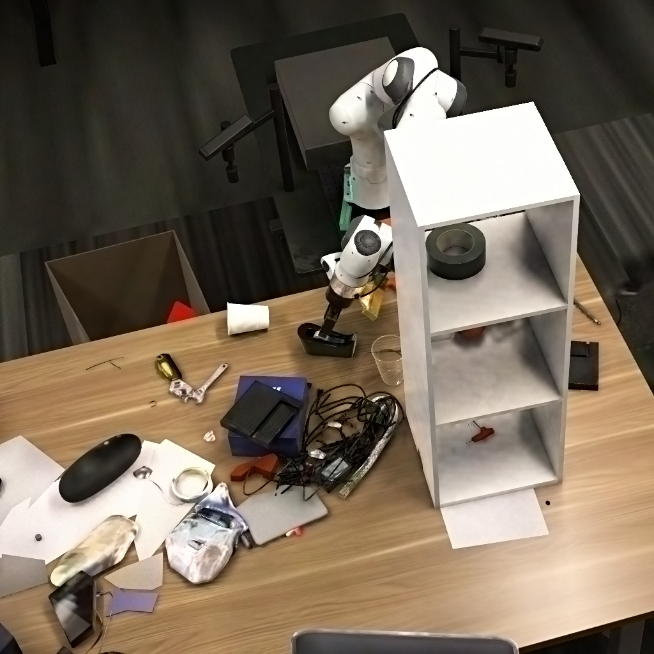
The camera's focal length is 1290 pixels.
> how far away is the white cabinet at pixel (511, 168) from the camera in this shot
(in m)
2.49m.
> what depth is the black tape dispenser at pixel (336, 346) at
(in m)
3.39m.
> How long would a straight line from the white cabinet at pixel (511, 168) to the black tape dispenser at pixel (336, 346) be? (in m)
1.02m.
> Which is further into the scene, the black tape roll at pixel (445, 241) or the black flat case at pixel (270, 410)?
The black flat case.
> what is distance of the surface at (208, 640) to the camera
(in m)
2.88m.
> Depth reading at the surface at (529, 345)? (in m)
2.97m.
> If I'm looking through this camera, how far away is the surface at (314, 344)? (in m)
3.40m.
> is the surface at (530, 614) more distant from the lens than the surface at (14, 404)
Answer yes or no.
No.
